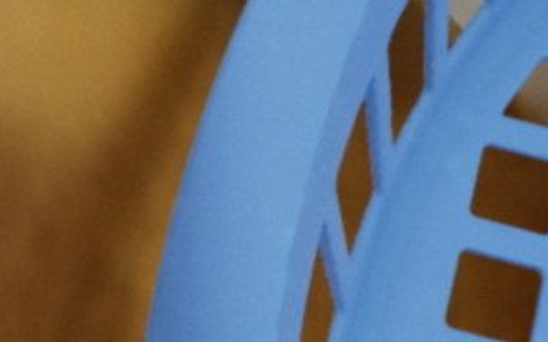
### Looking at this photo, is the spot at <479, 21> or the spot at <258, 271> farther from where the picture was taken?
The spot at <479, 21> is more distant.

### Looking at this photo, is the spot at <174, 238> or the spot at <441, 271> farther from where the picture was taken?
The spot at <441, 271> is more distant.

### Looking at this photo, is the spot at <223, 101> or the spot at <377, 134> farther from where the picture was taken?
The spot at <377, 134> is more distant.

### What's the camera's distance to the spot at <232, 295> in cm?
10.4 cm or so.

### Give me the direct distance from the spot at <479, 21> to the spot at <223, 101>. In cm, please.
7.5 cm or so.

